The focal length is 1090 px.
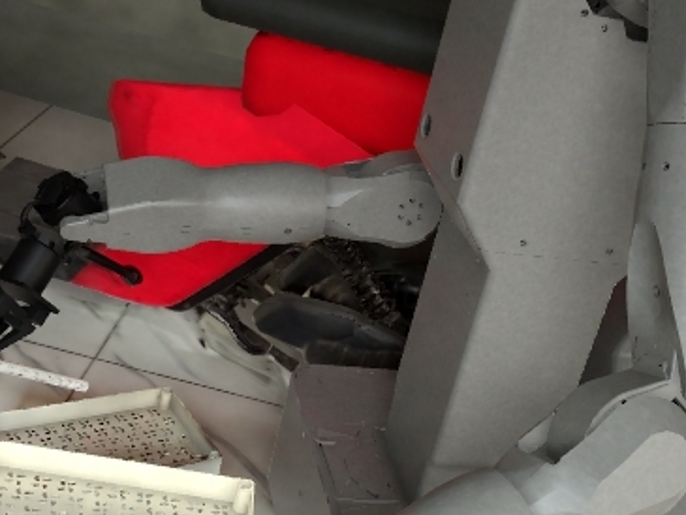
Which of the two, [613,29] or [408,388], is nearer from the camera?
[613,29]

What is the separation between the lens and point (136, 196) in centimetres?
130.7

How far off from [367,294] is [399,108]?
344 mm

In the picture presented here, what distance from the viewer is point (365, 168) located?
1.452 m

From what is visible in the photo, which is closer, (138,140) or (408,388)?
(408,388)

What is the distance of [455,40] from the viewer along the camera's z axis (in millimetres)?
1221

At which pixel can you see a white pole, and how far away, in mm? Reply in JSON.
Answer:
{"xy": [4, 369], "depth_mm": 1291}

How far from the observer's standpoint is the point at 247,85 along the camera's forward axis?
5.396 ft

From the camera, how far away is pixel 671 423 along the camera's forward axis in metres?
0.922

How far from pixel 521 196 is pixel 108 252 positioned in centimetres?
90.6

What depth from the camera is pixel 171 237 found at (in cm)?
134.8

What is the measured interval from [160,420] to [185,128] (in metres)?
0.466

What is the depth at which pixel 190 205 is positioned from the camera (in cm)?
132.1

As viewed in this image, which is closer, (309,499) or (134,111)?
(309,499)

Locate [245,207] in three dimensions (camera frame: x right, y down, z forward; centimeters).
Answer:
(-12.1, -6.2, 134.8)

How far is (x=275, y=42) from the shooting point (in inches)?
63.39

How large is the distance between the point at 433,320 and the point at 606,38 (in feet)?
1.382

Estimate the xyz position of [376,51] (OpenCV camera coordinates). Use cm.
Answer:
(4.8, -29.1, 155.1)
